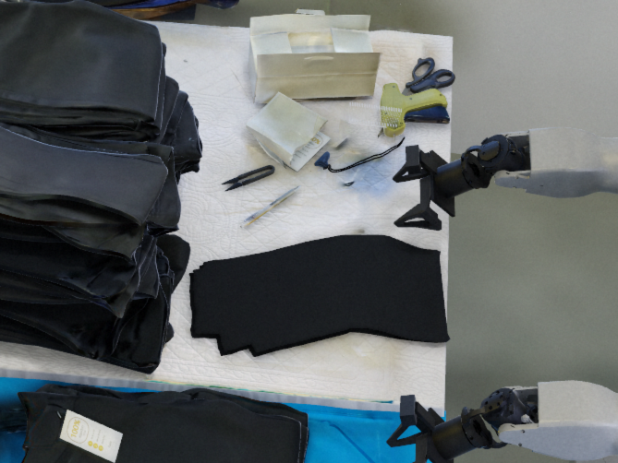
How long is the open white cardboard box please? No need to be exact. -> 0.2 metres
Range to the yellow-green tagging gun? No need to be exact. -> 3.7 metres
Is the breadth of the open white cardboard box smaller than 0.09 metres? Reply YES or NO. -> NO
